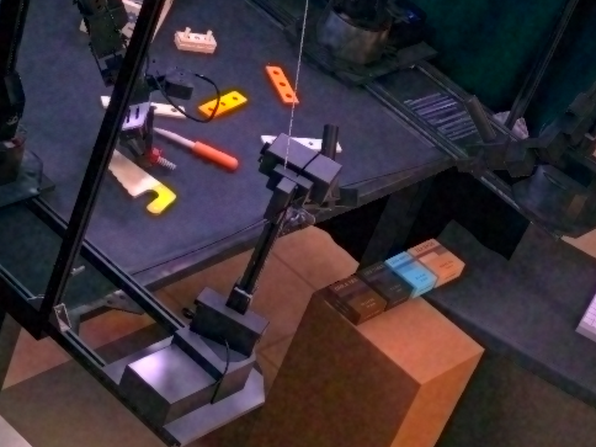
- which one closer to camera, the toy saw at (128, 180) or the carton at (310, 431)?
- the toy saw
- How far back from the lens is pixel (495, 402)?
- about 11.7 ft
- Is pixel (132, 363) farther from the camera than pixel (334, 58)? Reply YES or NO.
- NO
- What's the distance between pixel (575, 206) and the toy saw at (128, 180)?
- about 2.7 ft
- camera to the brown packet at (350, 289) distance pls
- about 11.2 ft
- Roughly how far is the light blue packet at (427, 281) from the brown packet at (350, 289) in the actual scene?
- about 0.6 ft
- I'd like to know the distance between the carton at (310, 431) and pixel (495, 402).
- about 1.2 ft
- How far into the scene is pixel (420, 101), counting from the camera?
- about 11.7 ft
